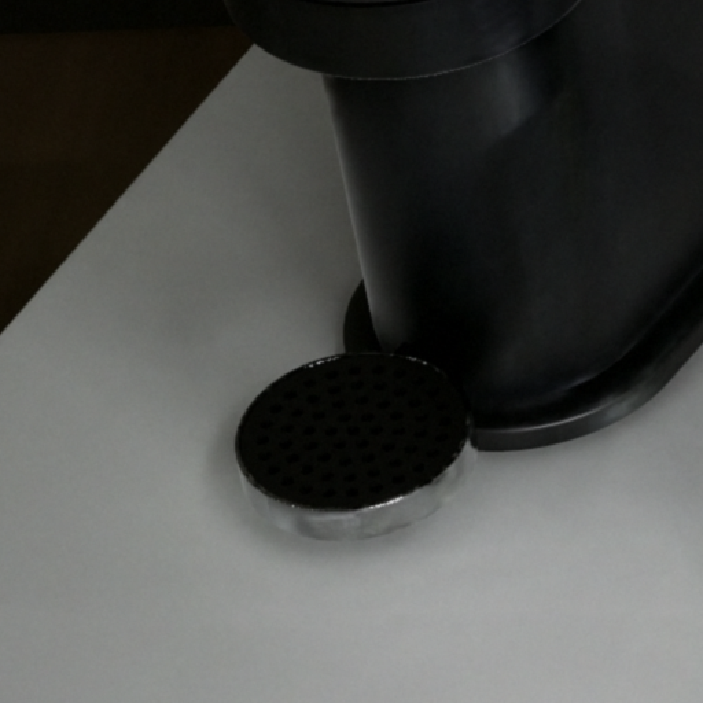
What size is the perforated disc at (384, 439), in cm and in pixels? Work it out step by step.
True size ~ 8.9 cm
Edges: (239, 469), (473, 422)
Apparent size = sqrt((473 - 239)**2 + (469 - 422)**2) = 239 px
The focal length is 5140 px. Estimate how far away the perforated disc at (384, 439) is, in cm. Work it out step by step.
Depth = focal length * true size / apparent size = 5140 * 8.9 / 239 = 191.4 cm
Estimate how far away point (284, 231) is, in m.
2.074
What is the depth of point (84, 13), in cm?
341.8
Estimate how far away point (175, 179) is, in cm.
210.9
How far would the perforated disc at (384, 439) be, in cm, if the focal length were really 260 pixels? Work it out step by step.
Depth = focal length * true size / apparent size = 260 * 8.9 / 239 = 9.7 cm
